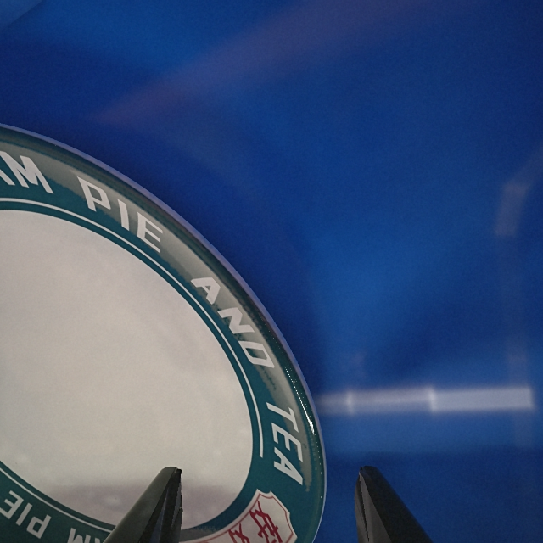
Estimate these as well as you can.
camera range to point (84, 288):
4.3 inches.
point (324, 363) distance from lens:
4.0 inches.
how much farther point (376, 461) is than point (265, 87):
1.2 inches.
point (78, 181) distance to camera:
3.3 inches.
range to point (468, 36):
2.7 inches.
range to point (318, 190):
3.4 inches.
